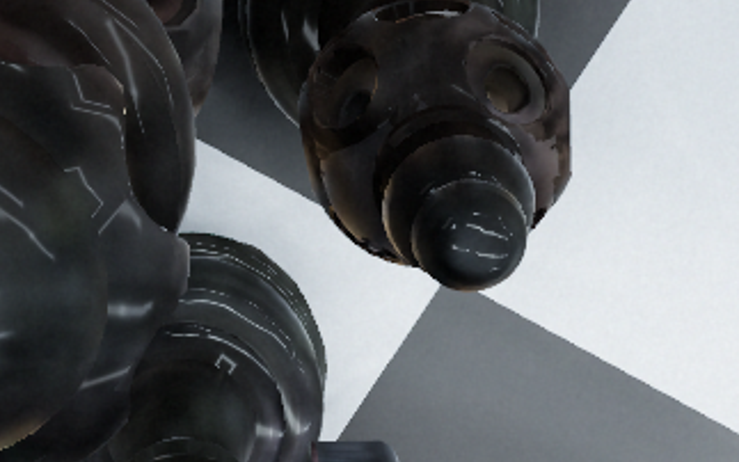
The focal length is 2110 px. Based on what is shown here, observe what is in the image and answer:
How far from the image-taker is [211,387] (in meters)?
0.192

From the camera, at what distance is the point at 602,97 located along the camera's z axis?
21.0cm

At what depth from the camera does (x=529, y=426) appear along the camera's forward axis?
22.2 centimetres

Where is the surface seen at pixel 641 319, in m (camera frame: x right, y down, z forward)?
(0.028, 0.009, 0.219)

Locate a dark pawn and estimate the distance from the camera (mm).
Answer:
(438, 174), 146 mm

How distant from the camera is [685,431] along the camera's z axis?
22.4cm

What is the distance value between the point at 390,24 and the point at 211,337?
0.046 m

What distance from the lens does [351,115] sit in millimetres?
159

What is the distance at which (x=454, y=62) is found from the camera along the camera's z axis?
6.12 inches

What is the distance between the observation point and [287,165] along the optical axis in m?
0.211

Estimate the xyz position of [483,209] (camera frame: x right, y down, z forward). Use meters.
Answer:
(0.008, -0.001, 0.141)

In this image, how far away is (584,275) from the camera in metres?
0.217
